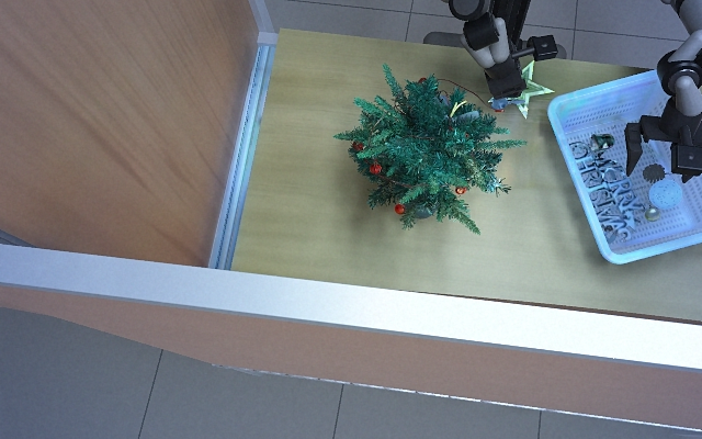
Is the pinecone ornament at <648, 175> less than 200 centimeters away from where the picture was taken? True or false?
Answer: true
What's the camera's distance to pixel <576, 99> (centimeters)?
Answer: It's about 123 centimeters away.
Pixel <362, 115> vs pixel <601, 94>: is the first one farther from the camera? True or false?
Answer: false
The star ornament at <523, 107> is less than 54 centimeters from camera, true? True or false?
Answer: false
